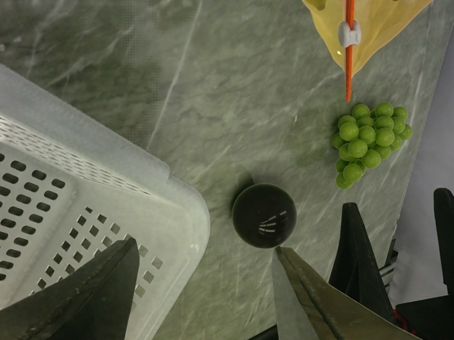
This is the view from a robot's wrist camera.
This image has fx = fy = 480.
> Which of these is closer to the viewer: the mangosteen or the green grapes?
mangosteen
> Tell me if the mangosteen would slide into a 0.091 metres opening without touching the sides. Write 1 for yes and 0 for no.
1
